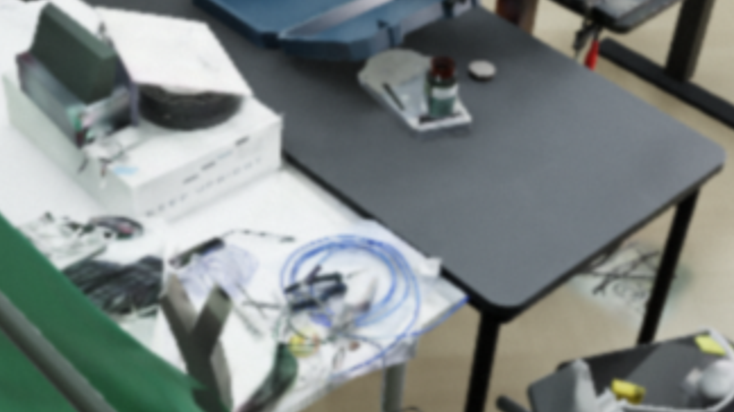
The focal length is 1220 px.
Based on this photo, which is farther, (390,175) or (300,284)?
(390,175)

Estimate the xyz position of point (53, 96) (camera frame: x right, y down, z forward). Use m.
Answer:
(-0.535, -0.187, 2.134)

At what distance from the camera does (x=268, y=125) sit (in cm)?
223.0

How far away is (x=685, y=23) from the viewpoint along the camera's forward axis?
373.3 cm

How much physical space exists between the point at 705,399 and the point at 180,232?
38.67 inches

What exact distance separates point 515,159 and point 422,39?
0.438 meters

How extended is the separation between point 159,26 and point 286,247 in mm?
501

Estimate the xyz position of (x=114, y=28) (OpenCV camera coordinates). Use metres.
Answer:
(-0.451, -0.318, 2.232)

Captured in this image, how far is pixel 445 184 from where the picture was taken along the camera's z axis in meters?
2.265

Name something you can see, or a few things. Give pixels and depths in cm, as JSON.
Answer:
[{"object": "silver plate", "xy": [386, 69], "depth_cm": 250.0}, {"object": "bottle", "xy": [445, 98], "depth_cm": 234.4}]

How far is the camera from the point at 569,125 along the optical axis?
2.432m

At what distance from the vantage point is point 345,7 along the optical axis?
103.27 inches

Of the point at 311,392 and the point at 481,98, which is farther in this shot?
the point at 481,98

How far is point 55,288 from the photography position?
927mm

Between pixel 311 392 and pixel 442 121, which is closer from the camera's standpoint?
pixel 311 392

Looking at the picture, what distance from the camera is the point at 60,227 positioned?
2042mm

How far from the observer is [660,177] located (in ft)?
7.614

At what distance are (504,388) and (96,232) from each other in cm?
118.4
